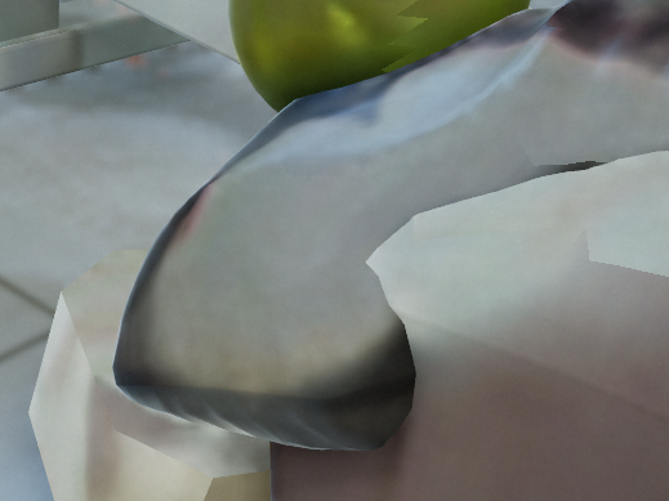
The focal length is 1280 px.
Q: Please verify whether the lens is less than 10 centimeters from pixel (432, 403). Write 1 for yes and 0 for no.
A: 0
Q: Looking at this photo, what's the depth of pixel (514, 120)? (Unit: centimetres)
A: 29.0 centimeters.
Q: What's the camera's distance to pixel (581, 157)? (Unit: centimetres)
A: 28.4 centimeters.
